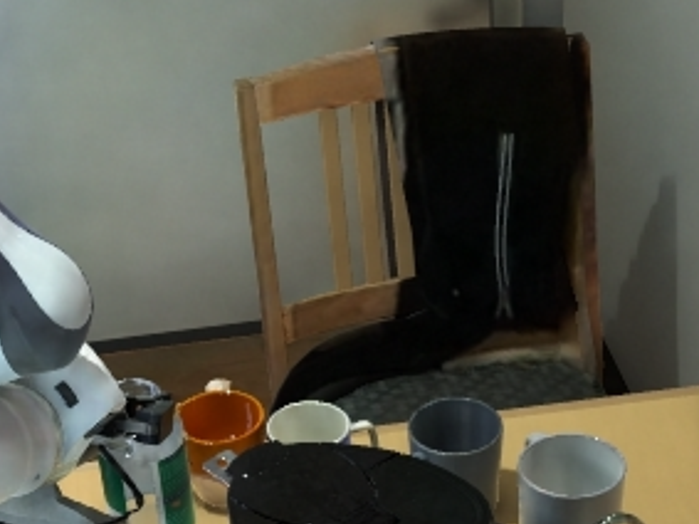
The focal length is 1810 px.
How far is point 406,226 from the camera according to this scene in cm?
245.7

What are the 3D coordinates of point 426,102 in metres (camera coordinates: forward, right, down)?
(2.367, 0.096, -0.203)

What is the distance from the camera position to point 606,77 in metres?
2.940

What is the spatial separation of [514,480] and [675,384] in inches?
40.65

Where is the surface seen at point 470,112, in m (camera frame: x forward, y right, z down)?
(2.384, 0.153, -0.191)

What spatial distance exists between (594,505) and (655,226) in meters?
1.252

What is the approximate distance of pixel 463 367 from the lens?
243.9 cm

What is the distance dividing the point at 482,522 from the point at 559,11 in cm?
206.0

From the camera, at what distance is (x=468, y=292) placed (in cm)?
246.2

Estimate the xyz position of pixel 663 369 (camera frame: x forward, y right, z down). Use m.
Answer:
(2.806, 0.467, 0.163)

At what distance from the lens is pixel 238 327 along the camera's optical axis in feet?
11.110

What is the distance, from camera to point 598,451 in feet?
5.305

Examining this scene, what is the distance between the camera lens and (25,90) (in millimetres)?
3073

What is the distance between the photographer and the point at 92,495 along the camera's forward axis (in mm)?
1775

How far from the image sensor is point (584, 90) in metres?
2.378

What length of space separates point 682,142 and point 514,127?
0.311 metres
